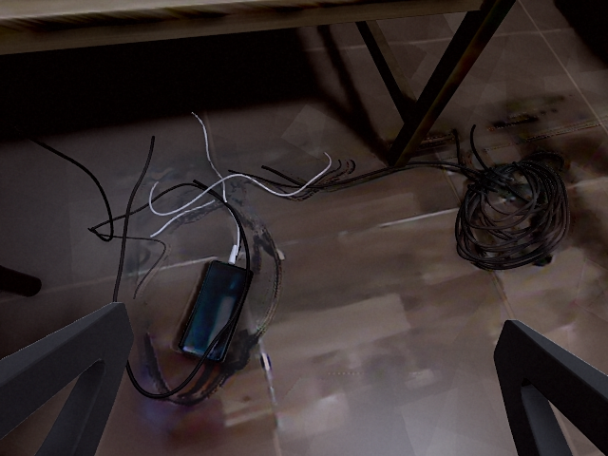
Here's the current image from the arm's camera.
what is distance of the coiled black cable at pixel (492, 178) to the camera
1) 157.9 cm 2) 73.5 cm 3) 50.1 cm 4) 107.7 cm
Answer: 2
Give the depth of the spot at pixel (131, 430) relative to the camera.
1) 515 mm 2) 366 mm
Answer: 1
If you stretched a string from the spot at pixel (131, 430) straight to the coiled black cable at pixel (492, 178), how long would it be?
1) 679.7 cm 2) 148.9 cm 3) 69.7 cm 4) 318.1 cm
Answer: 3
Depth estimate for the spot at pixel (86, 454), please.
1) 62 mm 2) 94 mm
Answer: 2
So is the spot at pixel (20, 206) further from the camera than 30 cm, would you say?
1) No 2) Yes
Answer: 2
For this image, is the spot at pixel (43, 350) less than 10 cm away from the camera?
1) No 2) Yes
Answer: 2
